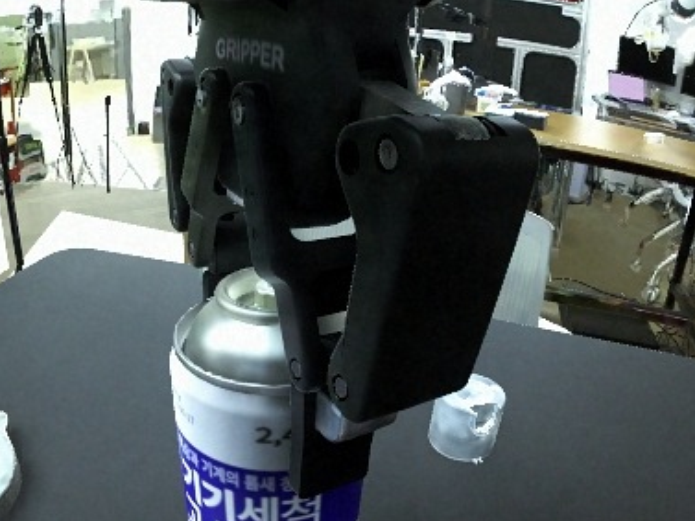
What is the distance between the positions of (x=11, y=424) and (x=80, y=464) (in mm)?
93

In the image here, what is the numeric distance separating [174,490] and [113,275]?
0.421 meters

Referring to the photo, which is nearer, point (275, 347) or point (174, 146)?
point (275, 347)

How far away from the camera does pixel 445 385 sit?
116mm

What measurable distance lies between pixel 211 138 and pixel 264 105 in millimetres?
31

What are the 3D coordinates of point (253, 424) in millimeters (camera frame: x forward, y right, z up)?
(145, -23, -41)

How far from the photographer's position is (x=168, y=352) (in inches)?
23.36

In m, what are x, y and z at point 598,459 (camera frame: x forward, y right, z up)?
(0.479, 0.225, -0.170)

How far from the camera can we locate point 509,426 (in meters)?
0.519

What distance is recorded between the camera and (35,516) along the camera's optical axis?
36.8 centimetres

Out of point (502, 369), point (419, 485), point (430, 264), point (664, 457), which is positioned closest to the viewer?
point (430, 264)

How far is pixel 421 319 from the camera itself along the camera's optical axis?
0.330 feet

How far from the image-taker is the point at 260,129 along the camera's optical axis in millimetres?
122

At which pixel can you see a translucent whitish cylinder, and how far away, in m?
(463,424), 0.459 m

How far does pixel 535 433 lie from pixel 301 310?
450 millimetres

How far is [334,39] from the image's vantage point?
104 mm

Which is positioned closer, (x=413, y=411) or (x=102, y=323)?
(x=413, y=411)

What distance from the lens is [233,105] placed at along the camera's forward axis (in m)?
0.127
